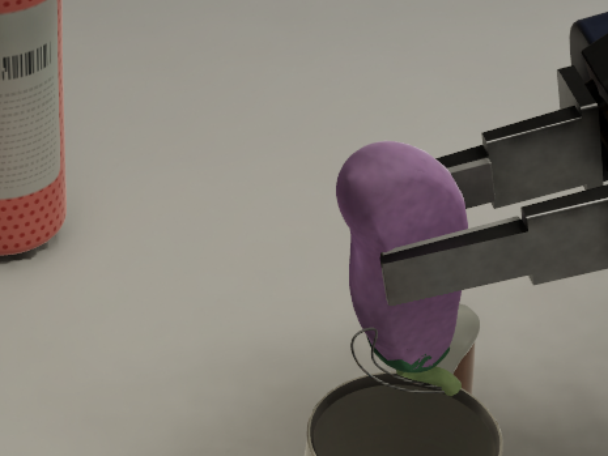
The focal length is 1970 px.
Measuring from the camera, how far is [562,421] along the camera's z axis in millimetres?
858

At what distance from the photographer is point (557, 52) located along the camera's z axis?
1.10 meters

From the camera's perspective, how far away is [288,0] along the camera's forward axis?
1131 mm

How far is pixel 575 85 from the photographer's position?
687mm

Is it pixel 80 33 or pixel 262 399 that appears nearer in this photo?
pixel 262 399

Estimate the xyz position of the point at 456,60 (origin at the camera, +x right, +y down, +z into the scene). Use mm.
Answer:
(85, -93, 1090)

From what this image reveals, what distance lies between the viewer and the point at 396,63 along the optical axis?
1084 millimetres

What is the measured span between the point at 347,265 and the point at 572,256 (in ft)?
0.96

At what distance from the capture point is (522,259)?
0.65 m

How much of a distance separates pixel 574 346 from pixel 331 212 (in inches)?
5.76

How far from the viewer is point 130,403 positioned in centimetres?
85.3

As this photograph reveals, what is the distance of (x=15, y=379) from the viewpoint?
86.1 centimetres

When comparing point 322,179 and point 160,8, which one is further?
point 160,8

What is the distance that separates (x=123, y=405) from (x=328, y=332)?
10.5 cm

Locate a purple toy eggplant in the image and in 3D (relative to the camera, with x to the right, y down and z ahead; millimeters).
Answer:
(382, 201), at (25, -8, 635)

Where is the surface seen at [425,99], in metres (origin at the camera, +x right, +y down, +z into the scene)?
(0.065, -0.069, 1.057)

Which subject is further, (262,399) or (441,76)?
(441,76)

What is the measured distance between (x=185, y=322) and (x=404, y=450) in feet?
0.54
